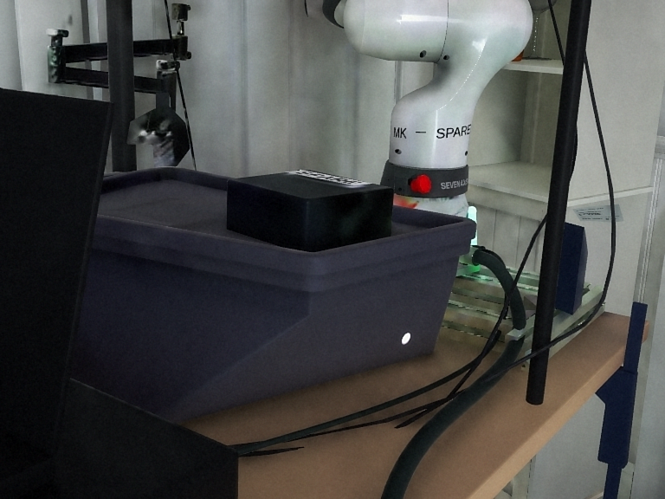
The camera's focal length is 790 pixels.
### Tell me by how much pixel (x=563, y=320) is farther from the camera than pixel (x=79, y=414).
39cm

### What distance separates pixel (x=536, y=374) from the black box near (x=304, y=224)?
29cm

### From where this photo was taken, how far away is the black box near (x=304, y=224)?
75cm

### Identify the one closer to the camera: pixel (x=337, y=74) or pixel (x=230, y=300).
Pixel (x=230, y=300)

